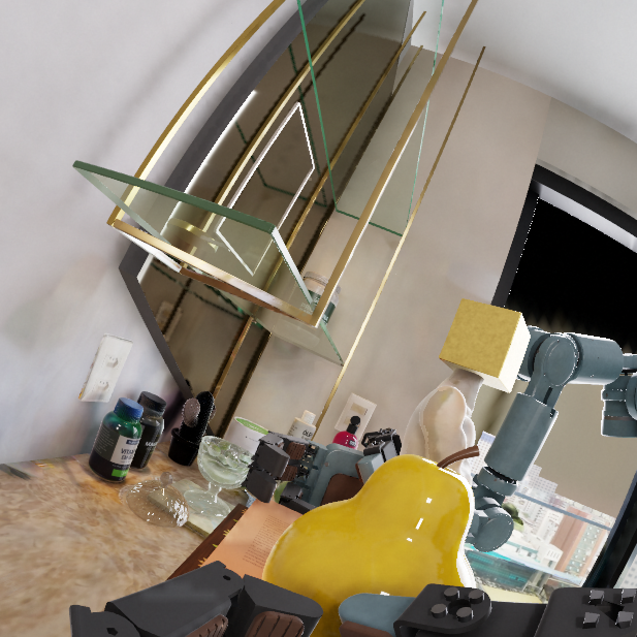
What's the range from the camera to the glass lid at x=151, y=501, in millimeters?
Around 512 millimeters.
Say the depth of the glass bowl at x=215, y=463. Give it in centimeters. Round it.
Around 60 centimeters.
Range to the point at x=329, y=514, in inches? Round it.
Around 6 inches.
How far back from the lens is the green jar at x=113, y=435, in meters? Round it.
Around 0.55 meters.
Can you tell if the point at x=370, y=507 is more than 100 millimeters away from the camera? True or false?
True.
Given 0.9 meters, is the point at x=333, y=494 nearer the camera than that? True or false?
True.
